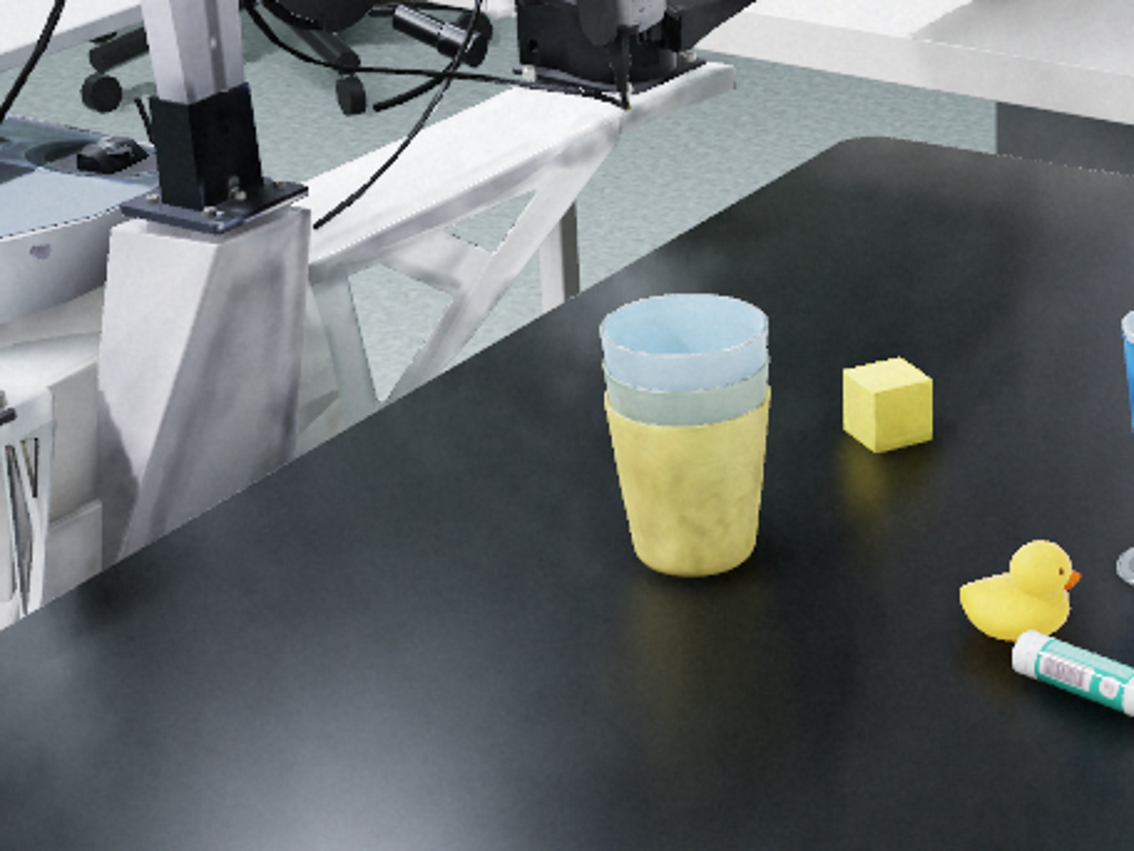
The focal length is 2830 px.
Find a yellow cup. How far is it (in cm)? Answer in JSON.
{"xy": [702, 508], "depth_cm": 129.7}
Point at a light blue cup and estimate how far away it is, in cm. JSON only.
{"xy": [712, 334], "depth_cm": 132.8}
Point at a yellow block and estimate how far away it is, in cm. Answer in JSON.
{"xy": [906, 406], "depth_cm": 144.5}
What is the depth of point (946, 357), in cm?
156.2
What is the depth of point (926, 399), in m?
1.450
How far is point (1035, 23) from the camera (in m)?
1.992
